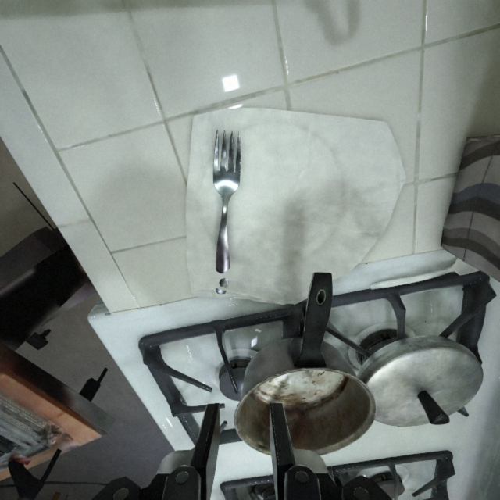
The pot at (332, 393) lies roughly 0.275 m from the fingertips.
To line the gripper up with the fork at (223, 179), it should move 0.024 m to the left and 0.152 m up.
In the wrist camera image, pointing straight at the surface at (317, 246) requires the gripper to move up.
